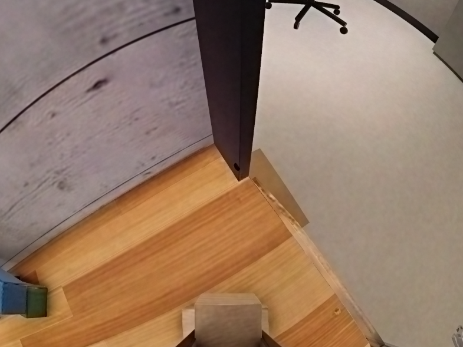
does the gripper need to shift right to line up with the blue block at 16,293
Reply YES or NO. NO
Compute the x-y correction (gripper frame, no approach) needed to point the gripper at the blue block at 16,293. left by 17.1 cm; down by 1.9 cm
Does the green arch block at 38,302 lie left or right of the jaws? left
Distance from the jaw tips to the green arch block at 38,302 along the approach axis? ~2.2 cm
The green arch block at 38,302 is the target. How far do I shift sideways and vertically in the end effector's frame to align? left by 17.1 cm; down by 4.4 cm
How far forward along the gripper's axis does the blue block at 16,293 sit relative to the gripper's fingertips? ~0.7 cm
